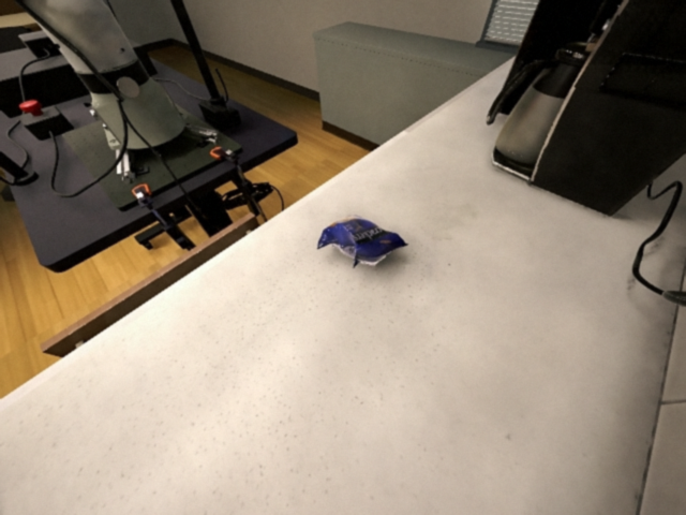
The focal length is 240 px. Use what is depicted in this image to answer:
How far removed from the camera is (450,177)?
57.5 centimetres

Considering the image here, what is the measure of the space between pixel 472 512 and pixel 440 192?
1.670 ft

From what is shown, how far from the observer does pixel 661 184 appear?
1.756 ft

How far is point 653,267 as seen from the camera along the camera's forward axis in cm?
41.3

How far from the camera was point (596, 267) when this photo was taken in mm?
417

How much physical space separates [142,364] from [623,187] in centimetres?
84.8

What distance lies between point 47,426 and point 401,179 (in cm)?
70.3

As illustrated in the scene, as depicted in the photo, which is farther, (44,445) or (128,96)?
(128,96)

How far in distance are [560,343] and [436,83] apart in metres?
1.675

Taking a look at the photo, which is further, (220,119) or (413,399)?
(220,119)

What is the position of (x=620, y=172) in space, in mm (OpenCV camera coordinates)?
(491, -151, 433)

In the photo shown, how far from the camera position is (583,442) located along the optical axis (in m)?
0.282

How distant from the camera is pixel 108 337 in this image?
37.7cm

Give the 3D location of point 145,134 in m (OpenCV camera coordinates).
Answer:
(-0.437, -0.271, 0.540)

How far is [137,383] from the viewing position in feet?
1.104

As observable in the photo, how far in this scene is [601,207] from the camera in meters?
0.480

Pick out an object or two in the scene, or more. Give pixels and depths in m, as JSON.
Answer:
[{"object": "black power cord", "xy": [636, 267], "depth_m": 0.360}, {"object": "blue snack bag", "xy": [347, 238], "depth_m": 0.397}]

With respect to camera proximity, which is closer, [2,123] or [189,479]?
[189,479]
